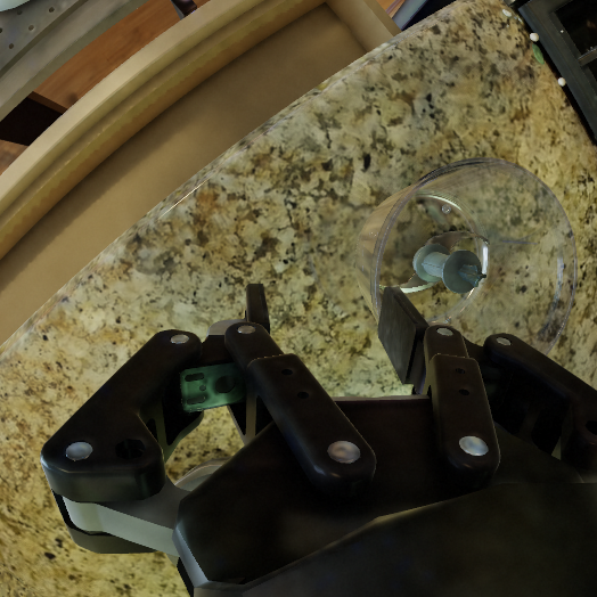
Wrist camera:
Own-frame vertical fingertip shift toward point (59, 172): Up.
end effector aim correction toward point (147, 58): Left by 0.11 m / up by 0.13 m.
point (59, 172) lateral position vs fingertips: Left by 0.21 m.
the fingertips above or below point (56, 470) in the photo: Above.
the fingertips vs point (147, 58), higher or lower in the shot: Lower.
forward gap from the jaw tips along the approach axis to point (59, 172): 0.23 m.
